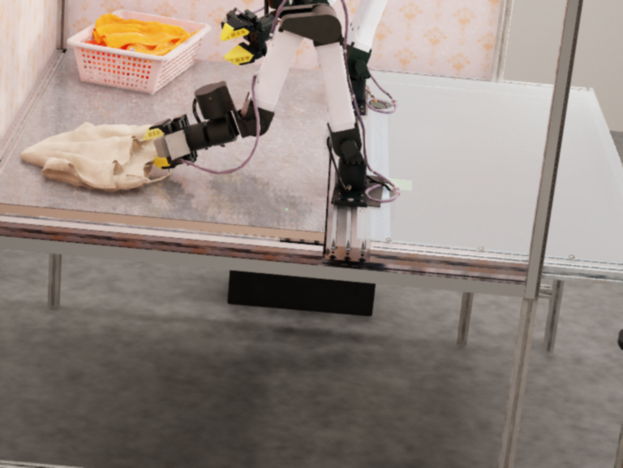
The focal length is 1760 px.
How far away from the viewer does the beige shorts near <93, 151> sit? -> Approximately 378 centimeters
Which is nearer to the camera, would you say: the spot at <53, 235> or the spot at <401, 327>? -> The spot at <53, 235>
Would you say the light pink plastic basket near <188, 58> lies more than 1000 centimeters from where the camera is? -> No
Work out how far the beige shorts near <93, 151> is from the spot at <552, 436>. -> Approximately 148 centimeters
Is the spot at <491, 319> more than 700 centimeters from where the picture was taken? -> No
